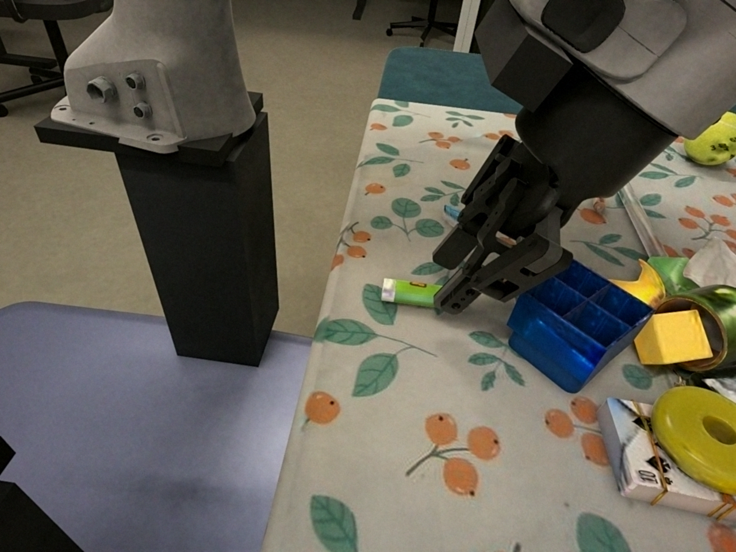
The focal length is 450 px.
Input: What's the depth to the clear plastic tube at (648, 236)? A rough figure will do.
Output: 45 cm.
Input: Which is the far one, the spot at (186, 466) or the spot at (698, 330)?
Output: The spot at (186, 466).
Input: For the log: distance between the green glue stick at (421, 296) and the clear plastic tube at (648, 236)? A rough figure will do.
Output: 26 cm.
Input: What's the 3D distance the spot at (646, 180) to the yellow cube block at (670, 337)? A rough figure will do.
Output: 33 cm.
